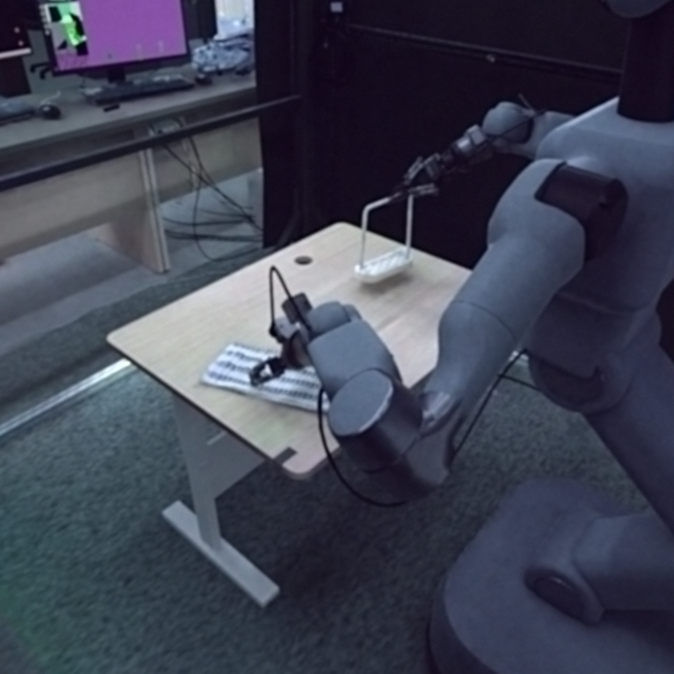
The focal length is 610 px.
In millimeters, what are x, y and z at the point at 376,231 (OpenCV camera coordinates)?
(176, -473, 2754)

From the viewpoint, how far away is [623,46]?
184.1 cm

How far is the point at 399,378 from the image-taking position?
762 millimetres

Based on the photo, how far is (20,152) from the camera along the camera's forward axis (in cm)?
208.3

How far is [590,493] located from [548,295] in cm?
97.4

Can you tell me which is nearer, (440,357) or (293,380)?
(440,357)

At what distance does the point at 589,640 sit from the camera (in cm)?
117.2

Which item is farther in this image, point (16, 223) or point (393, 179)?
point (393, 179)

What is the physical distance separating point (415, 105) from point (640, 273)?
1.781 metres

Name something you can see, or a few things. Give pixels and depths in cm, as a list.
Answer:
- small white towel rack (367, 270): 148.7 cm

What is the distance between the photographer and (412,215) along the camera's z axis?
257.3 centimetres

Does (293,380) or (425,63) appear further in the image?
(425,63)

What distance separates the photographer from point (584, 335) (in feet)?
2.984

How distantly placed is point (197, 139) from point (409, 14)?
1.046m

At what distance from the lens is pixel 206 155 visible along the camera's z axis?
2.789 metres

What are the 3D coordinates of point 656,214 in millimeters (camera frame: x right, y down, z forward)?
(378, -145, 732)

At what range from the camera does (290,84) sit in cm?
247.4

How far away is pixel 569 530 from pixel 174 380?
857mm
